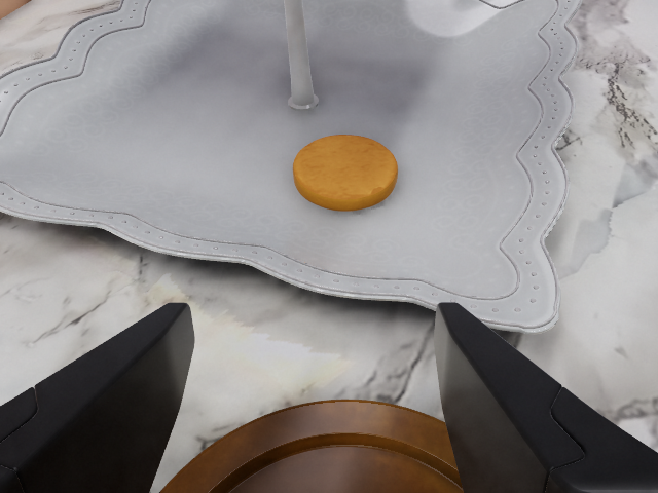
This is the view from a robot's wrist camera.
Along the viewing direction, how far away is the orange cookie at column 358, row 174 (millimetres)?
217
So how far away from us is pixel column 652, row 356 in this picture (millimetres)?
171
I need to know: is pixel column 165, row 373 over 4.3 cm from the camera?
Yes.
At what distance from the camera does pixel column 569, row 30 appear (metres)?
0.269
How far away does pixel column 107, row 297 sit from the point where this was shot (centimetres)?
19.3
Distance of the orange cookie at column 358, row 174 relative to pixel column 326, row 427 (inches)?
4.2
